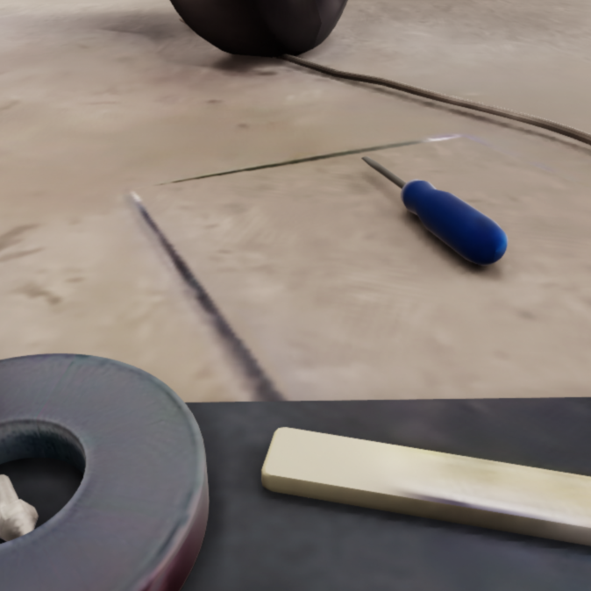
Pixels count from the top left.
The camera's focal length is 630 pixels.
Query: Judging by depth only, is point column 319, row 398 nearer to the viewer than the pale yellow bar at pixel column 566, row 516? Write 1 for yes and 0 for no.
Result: 0
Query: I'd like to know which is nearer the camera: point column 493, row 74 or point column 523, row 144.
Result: point column 523, row 144
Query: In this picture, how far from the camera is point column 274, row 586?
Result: 141 millimeters
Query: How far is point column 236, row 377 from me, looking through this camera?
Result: 211 millimeters
